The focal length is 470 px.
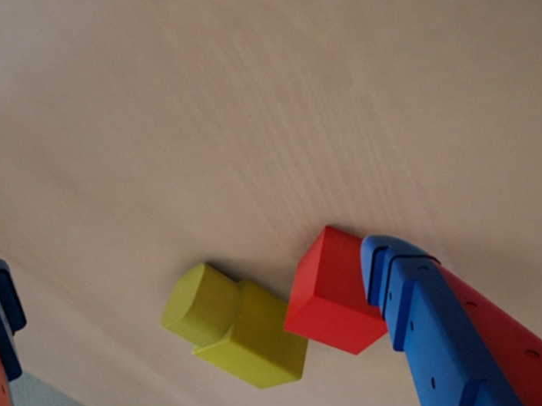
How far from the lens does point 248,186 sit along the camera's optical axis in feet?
0.54

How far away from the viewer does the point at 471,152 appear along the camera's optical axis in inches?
5.29

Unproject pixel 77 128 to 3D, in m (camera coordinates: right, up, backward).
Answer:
(-0.067, 0.026, -0.163)

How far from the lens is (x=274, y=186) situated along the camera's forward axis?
163 mm

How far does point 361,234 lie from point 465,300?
11.0cm

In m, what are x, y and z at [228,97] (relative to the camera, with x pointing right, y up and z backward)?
(-0.013, 0.031, -0.139)

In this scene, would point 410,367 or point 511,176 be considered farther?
point 511,176

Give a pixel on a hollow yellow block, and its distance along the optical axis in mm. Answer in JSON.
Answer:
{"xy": [239, 323], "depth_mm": 196}

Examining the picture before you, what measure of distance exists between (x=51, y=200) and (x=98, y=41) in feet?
0.30

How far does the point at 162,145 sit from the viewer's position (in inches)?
6.29

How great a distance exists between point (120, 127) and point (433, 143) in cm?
10.1

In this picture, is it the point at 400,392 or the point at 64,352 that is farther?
the point at 64,352

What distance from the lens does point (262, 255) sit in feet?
0.64

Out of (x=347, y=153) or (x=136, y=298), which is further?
(x=136, y=298)

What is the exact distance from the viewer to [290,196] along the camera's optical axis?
16.5cm

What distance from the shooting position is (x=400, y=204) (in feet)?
0.51

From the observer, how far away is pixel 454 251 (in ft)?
0.55

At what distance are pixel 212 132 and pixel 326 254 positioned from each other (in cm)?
5.7
